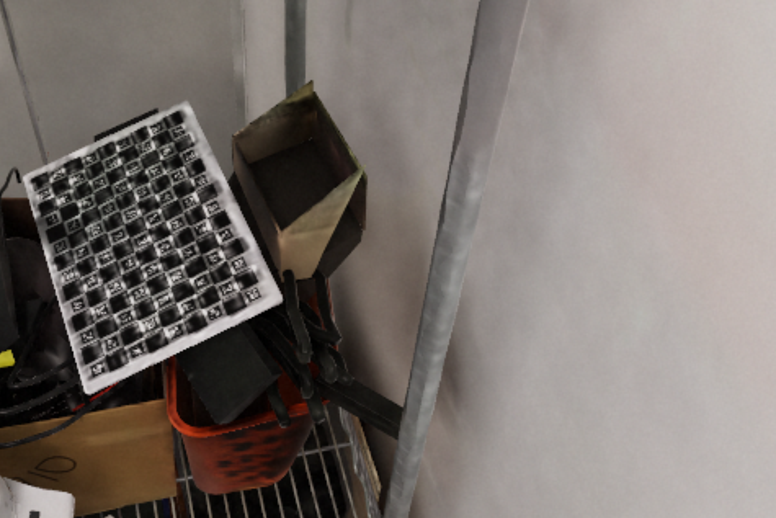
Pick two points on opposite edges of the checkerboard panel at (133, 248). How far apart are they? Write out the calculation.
Real span ≈ 19.8 cm
Edge pixels: (54, 286), (235, 201)
Span in pixels = √((235 - 54)² + (286 - 201)²) = 200 px
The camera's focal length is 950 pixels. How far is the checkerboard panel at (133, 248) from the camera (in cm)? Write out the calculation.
Distance = focal length · real span / span in pixels = 950 · 19.8 / 200 = 94.0 cm
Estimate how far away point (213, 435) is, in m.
0.914
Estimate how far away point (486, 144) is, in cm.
56.9
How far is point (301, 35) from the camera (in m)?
1.115
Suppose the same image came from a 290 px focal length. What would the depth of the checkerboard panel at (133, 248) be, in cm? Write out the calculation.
Distance = focal length · real span / span in pixels = 290 · 19.8 / 200 = 28.7 cm
